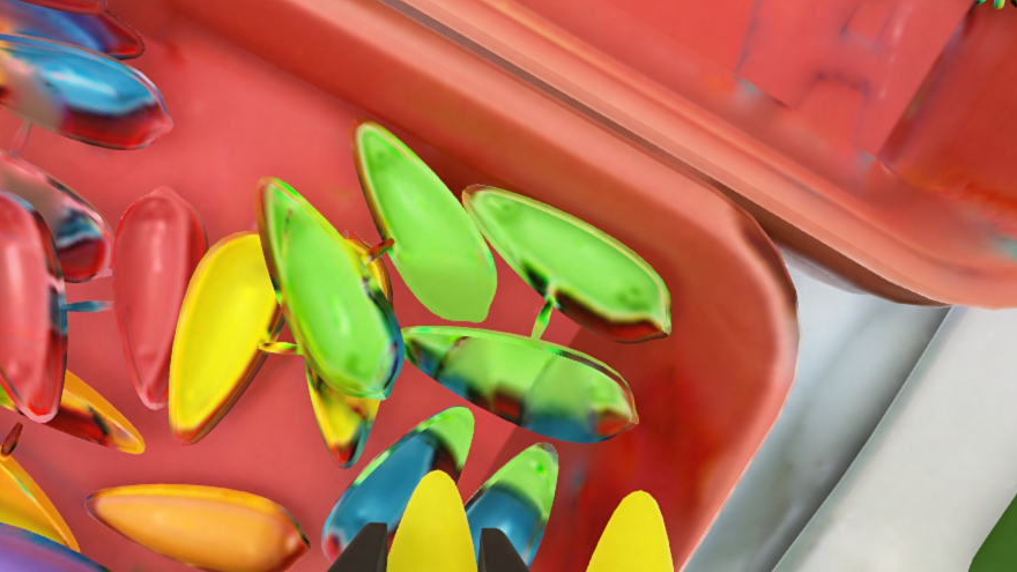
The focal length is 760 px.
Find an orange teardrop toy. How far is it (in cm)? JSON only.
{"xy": [250, 541], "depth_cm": 17.5}
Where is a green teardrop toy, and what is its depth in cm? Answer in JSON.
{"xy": [339, 284], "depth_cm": 15.7}
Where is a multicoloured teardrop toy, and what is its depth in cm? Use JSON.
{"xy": [111, 116], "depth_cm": 16.9}
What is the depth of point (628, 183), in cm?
13.2
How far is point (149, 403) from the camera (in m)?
0.17
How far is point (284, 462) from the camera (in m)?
0.18
